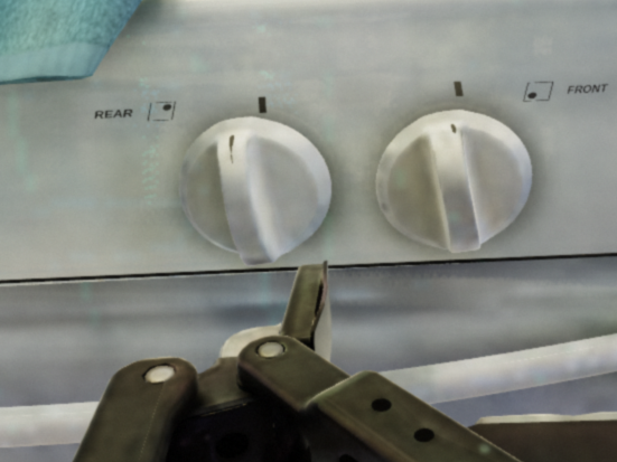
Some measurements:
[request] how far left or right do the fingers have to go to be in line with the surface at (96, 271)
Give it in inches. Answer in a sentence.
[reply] The off-center distance of the surface at (96, 271) from the gripper centerline is 6 in left.
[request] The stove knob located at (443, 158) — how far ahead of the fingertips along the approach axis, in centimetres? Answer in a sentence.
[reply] The along-axis distance from the fingertips to the stove knob located at (443, 158) works out to 5 cm.
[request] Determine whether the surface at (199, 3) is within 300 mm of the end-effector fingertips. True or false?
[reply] true
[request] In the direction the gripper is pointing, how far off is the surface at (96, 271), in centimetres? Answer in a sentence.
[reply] The approach depth from the fingertips to the surface at (96, 271) is about 8 cm.
